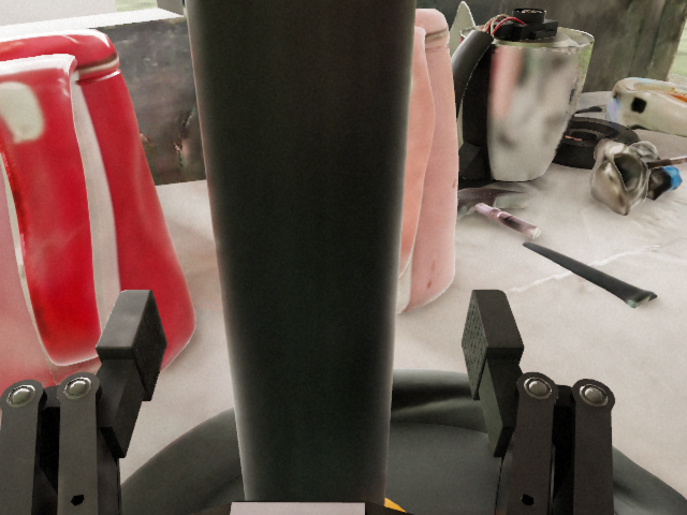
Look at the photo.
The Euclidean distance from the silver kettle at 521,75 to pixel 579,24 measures 68 cm.
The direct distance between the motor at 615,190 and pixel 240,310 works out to 66 cm.
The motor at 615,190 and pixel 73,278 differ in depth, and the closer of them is pixel 73,278.
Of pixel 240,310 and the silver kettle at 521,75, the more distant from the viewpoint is the silver kettle at 521,75.
